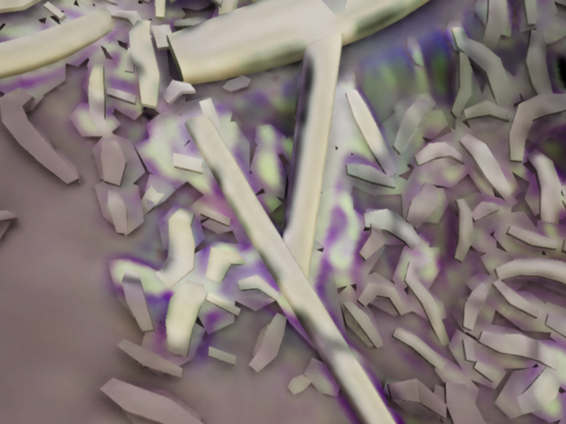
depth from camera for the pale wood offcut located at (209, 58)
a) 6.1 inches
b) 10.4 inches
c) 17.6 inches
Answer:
a)
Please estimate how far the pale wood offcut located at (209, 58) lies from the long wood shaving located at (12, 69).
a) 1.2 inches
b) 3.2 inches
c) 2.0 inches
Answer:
c)
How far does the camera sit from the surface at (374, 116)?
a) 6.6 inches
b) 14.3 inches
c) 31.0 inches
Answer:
a)
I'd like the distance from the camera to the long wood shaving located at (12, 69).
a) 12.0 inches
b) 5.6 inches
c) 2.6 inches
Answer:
b)
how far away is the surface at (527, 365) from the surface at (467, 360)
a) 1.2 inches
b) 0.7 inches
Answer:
b)
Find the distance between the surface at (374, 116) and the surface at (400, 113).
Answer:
0.4 inches.
